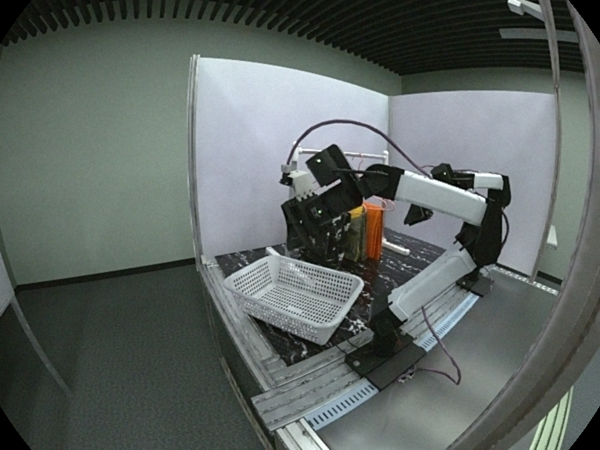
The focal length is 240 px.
- est. distance the spot at (x=474, y=380) to the spot at (x=334, y=164) (inches): 23
- further back: the orange trousers at (x=374, y=229) or the white plastic basket at (x=274, y=266): orange trousers
- which nearer the spot at (x=474, y=380) vs the spot at (x=251, y=316): spot at (x=474, y=380)
- the spot at (x=219, y=380) distance from the white plastic basket at (x=274, y=266) (inches): 36
